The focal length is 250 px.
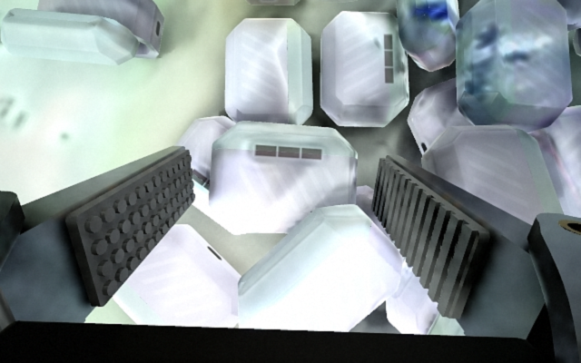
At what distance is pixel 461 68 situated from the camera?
0.109m

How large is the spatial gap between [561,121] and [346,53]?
0.106 metres

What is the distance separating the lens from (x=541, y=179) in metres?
0.092

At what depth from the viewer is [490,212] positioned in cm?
5.2

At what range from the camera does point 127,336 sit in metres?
0.023

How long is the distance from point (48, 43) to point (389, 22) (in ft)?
0.503

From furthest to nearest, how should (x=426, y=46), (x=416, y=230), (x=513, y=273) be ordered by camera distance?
(x=426, y=46) → (x=416, y=230) → (x=513, y=273)

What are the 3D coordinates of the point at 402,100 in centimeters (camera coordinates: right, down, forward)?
(5.3, -3.9, 12.0)

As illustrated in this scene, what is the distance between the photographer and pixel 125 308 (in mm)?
107

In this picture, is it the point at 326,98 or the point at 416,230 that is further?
the point at 326,98

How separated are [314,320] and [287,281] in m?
0.019

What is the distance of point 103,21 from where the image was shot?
10.7 centimetres

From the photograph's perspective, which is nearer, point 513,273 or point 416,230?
point 513,273

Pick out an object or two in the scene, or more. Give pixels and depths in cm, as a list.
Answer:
- white case (315, 173): 9.5 cm

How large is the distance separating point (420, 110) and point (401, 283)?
82mm

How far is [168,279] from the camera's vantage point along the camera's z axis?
0.353 ft

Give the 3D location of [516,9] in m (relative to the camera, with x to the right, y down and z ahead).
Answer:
(0.092, -0.070, 0.102)

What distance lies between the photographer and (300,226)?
8.5cm
